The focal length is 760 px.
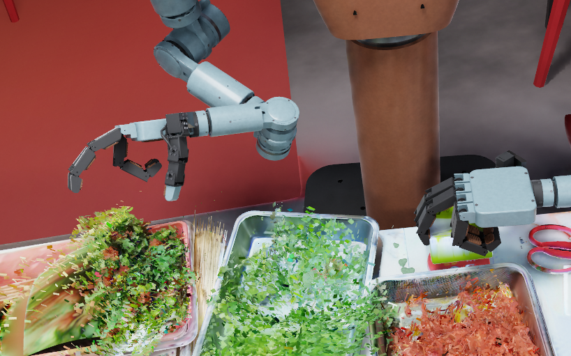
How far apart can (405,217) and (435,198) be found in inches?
12.14

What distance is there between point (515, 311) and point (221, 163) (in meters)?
1.33

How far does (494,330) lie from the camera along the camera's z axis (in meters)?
1.15

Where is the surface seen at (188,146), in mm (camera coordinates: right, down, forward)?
(-309, -100, 2438)

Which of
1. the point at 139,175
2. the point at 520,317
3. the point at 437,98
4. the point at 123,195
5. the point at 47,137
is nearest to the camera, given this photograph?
the point at 520,317

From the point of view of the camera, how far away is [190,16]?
1337 mm

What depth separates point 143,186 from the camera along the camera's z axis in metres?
2.34

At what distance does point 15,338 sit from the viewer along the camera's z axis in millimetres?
1312

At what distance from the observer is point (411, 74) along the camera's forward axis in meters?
1.25

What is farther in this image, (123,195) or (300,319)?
(123,195)

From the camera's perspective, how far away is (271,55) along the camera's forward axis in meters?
2.72

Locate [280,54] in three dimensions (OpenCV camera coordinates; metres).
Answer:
(-0.018, -0.441, 2.712)

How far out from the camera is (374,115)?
132.2 centimetres

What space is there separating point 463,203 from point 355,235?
0.26m

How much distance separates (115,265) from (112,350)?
0.13 meters

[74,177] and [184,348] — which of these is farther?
[184,348]

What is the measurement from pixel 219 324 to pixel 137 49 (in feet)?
6.03

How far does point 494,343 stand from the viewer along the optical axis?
1.15 metres

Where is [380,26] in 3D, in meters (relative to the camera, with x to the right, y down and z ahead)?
(0.145, -0.232, 1.158)

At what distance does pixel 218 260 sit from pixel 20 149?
56.74 inches

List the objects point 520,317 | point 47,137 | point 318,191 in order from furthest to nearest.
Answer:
1. point 47,137
2. point 318,191
3. point 520,317

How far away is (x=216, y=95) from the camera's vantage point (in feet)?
4.36

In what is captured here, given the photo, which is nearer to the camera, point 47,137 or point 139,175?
point 139,175
